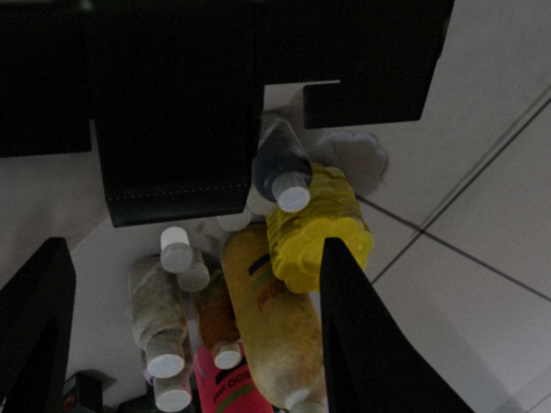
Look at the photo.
distance camera the small cylindrical container @ (180, 260)
Measure in cm.

It's 55.9cm away.

how far is the spot at (256, 239) off the gripper centerline, left or right, in cm?

For the spot at (256, 239): 2.4cm to the right.

How far forward, along the gripper's axis, is the spot at (154, 203) from the tips of the jaws, in cm?

Around 1.5cm to go.

Q: lateral offset of the small cylindrical container @ (180, 260) from the end effector's fingertips. Measure in cm.

Approximately 4.4cm to the left.

Operator check: the spot at (302, 34) left or right of TCP?

Right, I think.

